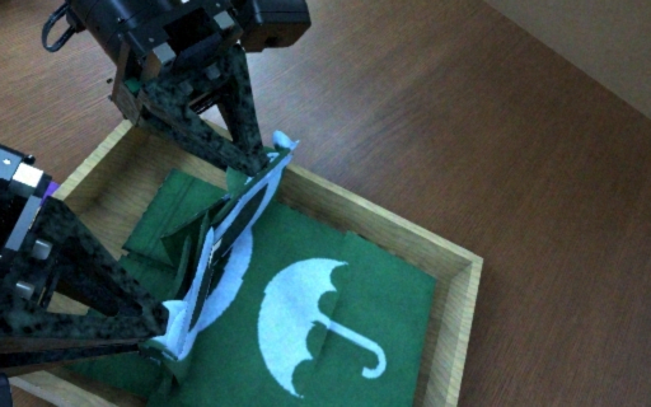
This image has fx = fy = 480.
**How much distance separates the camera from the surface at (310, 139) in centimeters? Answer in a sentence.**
In camera coordinates, the surface at (310, 139) has a depth of 45.3 cm.

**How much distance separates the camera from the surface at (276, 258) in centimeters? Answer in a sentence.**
In camera coordinates, the surface at (276, 258) has a depth of 34.4 cm.

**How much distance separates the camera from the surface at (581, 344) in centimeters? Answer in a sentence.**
In camera coordinates, the surface at (581, 344) has a depth of 41.8 cm.

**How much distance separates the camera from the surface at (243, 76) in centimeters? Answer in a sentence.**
In camera coordinates, the surface at (243, 76) has a depth of 30.1 cm.

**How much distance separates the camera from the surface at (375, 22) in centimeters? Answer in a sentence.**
In camera coordinates, the surface at (375, 22) has a depth of 58.6 cm.

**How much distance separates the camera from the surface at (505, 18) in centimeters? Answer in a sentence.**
In camera coordinates, the surface at (505, 18) has a depth of 68.6 cm.

